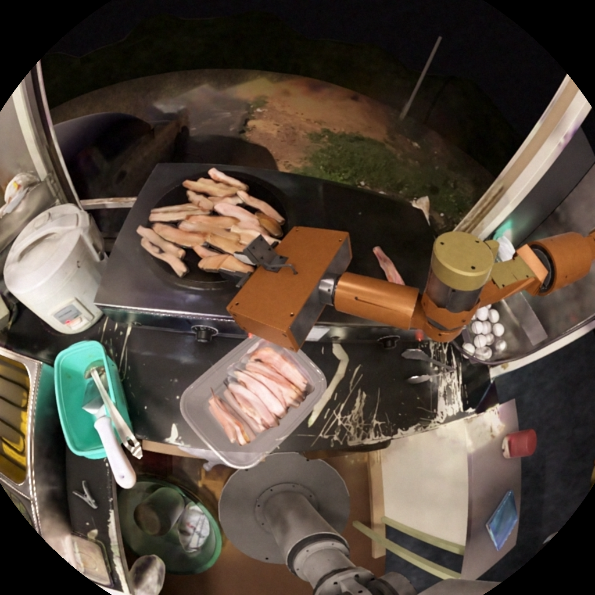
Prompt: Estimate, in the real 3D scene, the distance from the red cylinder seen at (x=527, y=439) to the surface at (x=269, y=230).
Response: Roughly 94.4 cm

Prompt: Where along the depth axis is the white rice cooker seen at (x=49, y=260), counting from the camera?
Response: Roughly 25.4 cm

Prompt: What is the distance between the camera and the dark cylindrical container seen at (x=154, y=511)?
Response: Roughly 56.1 cm

